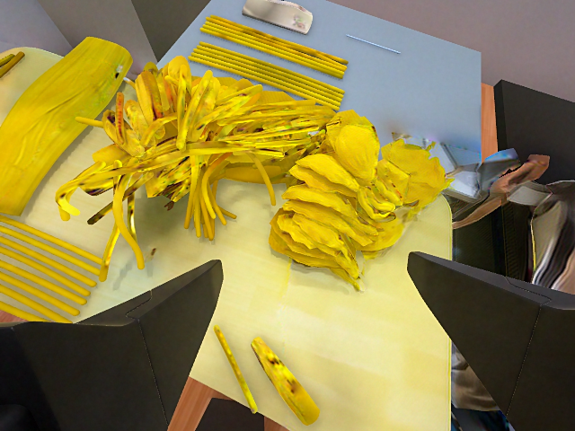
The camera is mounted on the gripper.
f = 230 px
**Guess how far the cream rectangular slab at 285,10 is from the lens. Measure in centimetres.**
I'd say 50.8 centimetres.

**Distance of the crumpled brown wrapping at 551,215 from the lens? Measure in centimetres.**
About 29.8 centimetres from the camera.

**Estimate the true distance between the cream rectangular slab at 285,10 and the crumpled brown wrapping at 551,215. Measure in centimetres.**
Estimated: 61.5 centimetres.

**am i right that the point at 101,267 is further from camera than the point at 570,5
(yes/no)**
no

